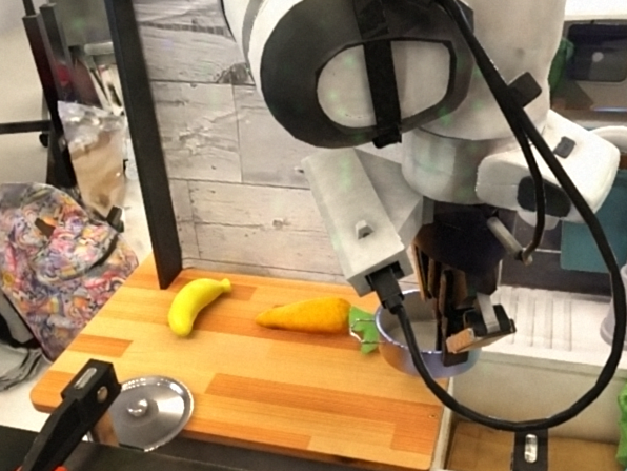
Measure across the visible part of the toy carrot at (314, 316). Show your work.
Physical size ~ 3.6 cm
Endpoints: (314, 299), (314, 334)
Size in pixels = 334 - 299 = 35 px
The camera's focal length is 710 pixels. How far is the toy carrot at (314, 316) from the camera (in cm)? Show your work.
Depth = focal length * physical size / size in pixels = 710 * 3.6 / 35 = 73.0 cm
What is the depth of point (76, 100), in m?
2.05
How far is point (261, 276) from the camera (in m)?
0.84
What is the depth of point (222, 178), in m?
0.79
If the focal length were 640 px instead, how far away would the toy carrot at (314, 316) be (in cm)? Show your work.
Depth = focal length * physical size / size in pixels = 640 * 3.6 / 35 = 65.8 cm
